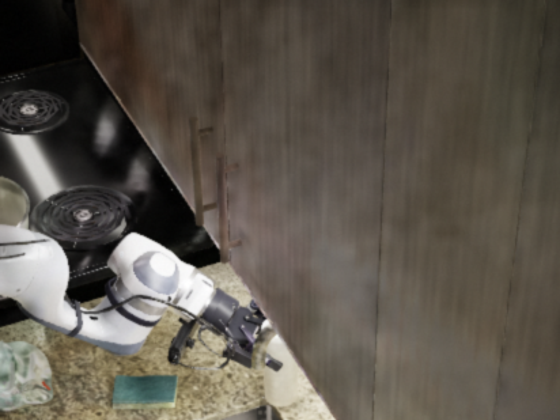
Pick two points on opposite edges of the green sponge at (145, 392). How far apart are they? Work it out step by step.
Actual size ≈ 11.5 cm
Opposite edges: (113, 392), (176, 392)
Size in the image = 176 − 113 = 63 px
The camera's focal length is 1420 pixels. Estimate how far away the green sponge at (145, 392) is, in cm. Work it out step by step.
Depth = focal length × actual size ÷ size in the image = 1420 × 11.5 ÷ 63 = 259.2 cm
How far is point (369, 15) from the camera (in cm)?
138.7
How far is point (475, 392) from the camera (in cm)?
141.5
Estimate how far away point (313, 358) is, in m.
1.828
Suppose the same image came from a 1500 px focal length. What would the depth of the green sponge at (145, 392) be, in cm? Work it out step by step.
Depth = focal length × actual size ÷ size in the image = 1500 × 11.5 ÷ 63 = 273.8 cm
